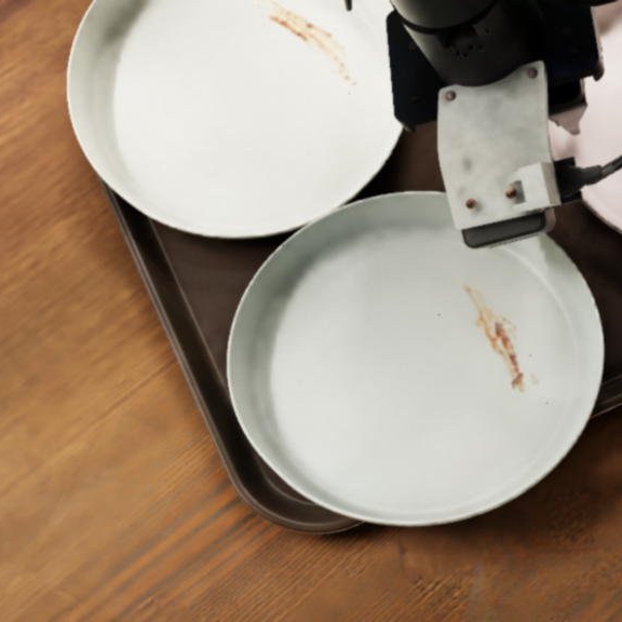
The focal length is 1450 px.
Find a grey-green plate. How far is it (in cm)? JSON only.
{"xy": [503, 352], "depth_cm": 72.8}
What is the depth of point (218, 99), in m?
0.796
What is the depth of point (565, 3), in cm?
64.5
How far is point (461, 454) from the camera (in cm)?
70.3
